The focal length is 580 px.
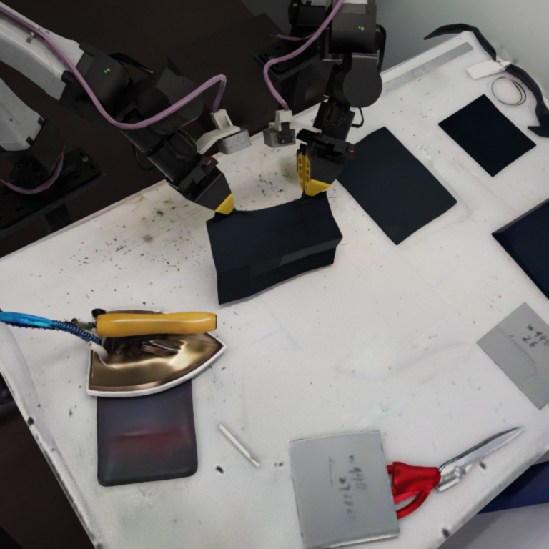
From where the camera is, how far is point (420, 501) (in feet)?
2.818

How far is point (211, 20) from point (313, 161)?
5.634ft

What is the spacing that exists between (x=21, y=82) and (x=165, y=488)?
1.783 meters

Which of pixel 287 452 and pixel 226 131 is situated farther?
pixel 287 452

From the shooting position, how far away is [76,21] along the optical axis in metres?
2.266

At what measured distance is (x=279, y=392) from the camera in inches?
36.15

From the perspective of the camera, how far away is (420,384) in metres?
0.952

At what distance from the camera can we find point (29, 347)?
0.904 m

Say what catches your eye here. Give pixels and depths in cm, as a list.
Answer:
- black sheet (241, 254): 89.8 cm
- clothes iron (117, 368): 85.7 cm
- black strap (482, 69): 128.0 cm
- gray card (337, 500): 84.9 cm

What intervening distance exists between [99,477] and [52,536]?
819 millimetres

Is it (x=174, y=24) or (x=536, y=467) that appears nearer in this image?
(x=536, y=467)

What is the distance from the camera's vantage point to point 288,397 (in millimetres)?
917

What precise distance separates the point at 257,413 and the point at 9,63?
0.591 metres

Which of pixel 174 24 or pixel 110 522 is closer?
pixel 110 522

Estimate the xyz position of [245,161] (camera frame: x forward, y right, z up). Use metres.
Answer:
(1.106, -0.055, 0.213)

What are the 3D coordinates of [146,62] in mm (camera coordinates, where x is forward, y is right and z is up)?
(2216, -484, 805)

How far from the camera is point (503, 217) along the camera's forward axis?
1119mm

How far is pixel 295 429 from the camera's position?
35.26 inches
